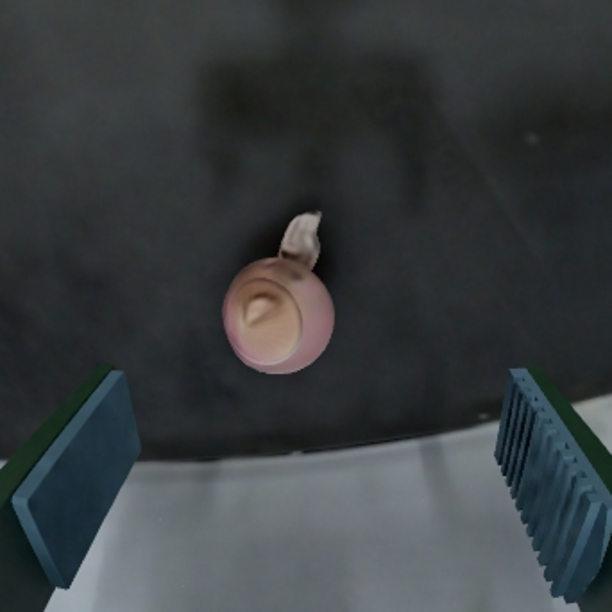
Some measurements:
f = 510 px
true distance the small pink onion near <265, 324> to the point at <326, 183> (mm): 48
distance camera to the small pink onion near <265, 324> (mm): 143
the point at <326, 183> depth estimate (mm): 154
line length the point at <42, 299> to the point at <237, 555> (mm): 126
